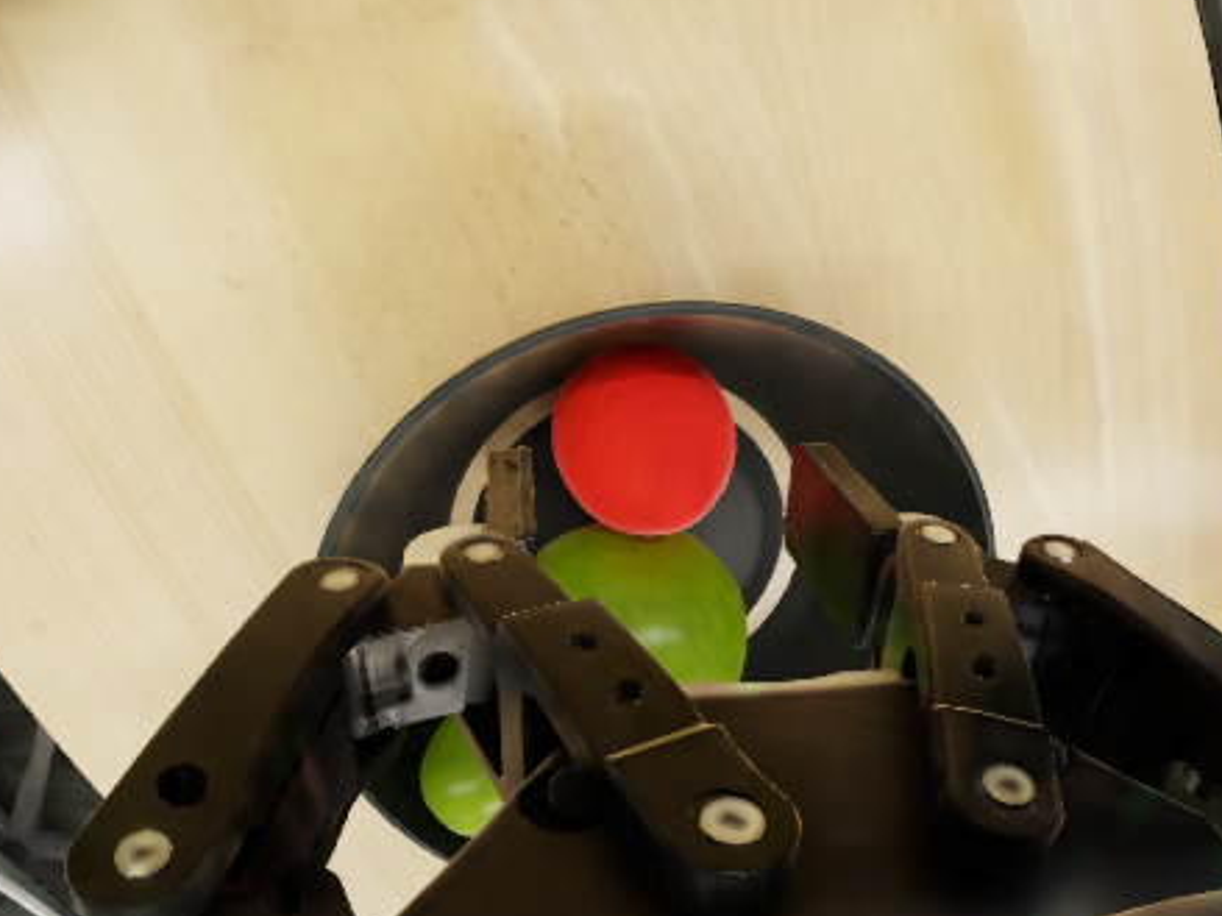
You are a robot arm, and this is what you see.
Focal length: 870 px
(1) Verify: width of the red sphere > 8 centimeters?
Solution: no
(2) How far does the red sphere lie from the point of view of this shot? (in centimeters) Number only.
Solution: 18.9
